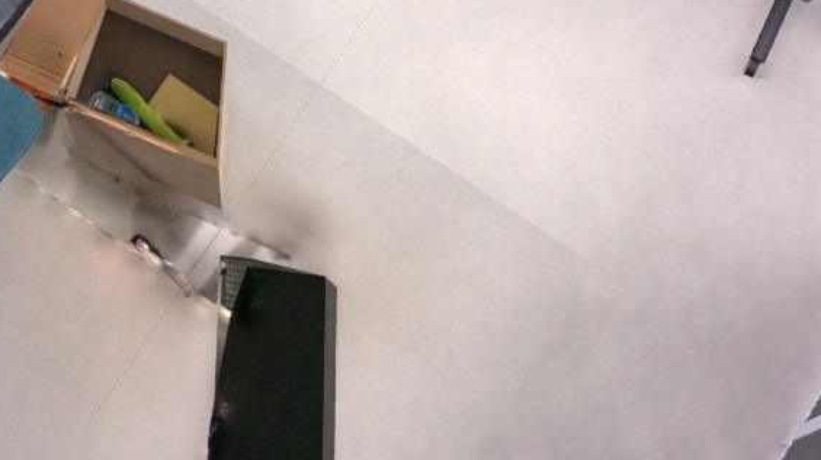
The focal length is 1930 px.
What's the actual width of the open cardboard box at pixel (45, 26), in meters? About 0.53 metres.
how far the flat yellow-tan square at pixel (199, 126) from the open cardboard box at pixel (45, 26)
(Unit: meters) About 0.41 metres.
